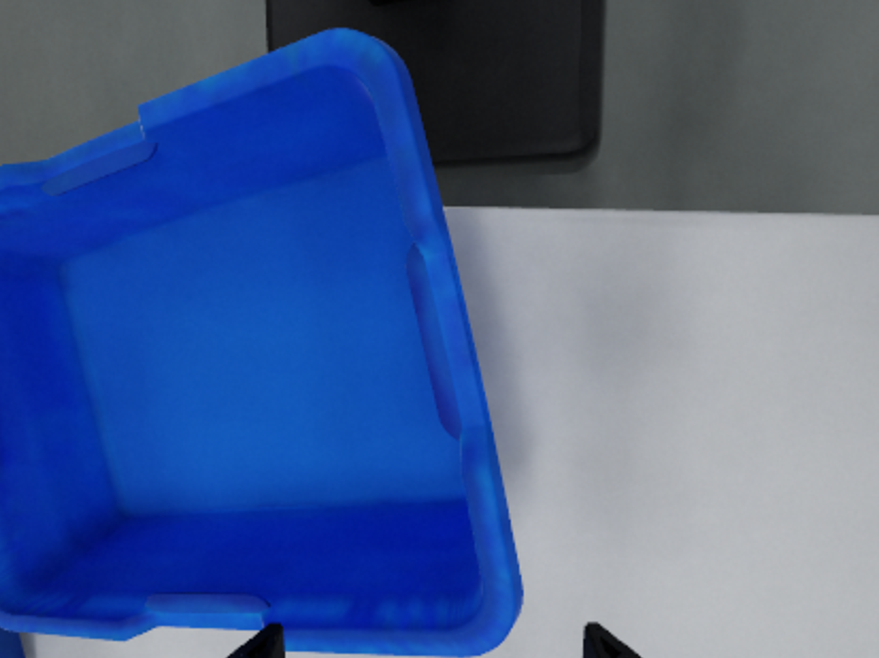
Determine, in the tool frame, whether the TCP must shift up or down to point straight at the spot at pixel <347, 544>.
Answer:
Down
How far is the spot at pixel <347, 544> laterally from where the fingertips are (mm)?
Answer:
Left 43 mm
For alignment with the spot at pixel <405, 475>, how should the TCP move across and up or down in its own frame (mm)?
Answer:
Left 14 mm, then down 39 mm
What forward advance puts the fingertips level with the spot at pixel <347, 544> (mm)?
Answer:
Around 121 mm
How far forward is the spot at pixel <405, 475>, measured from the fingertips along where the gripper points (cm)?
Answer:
Around 14.6 cm
